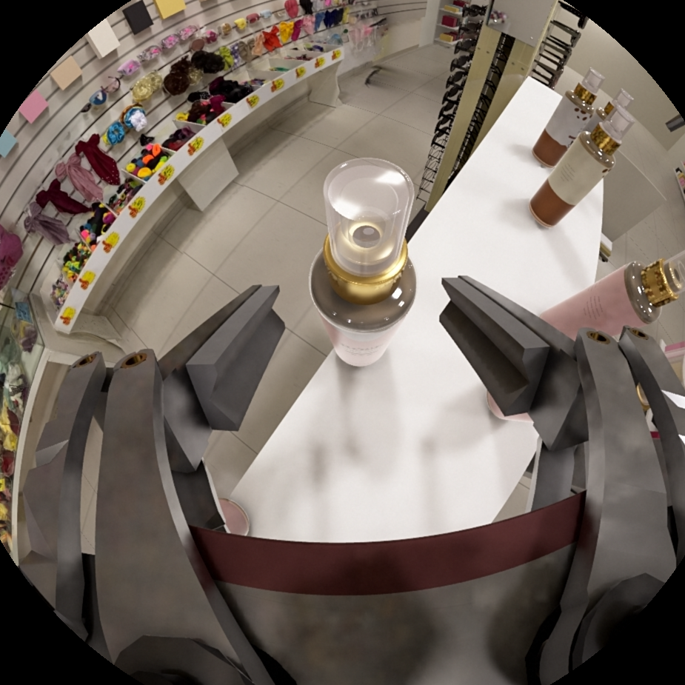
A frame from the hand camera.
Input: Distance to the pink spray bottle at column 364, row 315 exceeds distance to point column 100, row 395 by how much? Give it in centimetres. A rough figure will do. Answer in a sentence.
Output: It's 5 cm farther away.
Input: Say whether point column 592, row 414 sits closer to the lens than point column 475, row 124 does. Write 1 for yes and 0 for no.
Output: 1
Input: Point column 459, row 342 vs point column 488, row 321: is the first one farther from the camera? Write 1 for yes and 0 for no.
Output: 1
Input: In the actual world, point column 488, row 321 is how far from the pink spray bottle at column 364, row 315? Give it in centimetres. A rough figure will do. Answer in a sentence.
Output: It comes to 4 cm.
